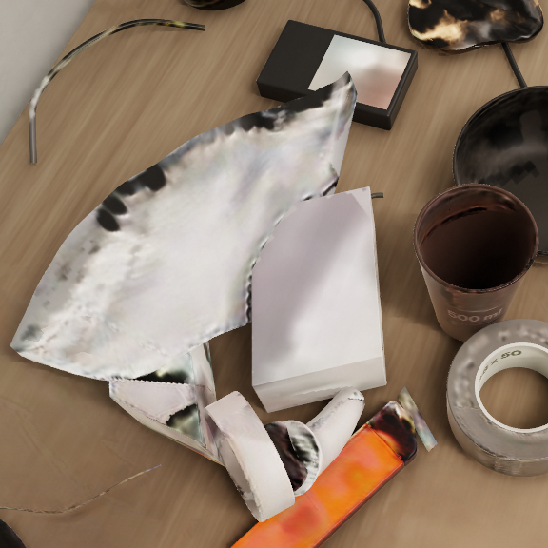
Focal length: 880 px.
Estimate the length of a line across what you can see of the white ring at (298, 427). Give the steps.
Physical size ≈ 12.0 cm
Edges: (226, 468), (361, 393)
Size in the image = √((361 - 226)² + (468 - 393)²) = 154 px
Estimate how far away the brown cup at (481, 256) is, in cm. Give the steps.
Physical size ≈ 8.7 cm
Edges: (423, 275), (538, 238)
Size in the image = √((538 - 423)² + (275 - 238)²) = 121 px
Distance = focal length · physical size / size in the image = 880 · 8.7 / 121 = 63.3 cm
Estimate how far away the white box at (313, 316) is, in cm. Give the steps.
Physical size ≈ 16.5 cm
Edges: (305, 200), (320, 400)
Size in the image = √((320 - 305)² + (400 - 200)²) = 201 px
Distance = focal length · physical size / size in the image = 880 · 16.5 / 201 = 72.2 cm
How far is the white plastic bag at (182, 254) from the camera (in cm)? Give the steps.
Physical size ≈ 30.2 cm
Edges: (25, 357), (345, 149)
Size in the image = √((345 - 25)² + (357 - 149)²) = 382 px
Distance = focal length · physical size / size in the image = 880 · 30.2 / 382 = 69.6 cm
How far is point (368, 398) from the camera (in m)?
0.72
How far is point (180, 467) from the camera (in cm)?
70.4
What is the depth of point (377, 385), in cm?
72.3
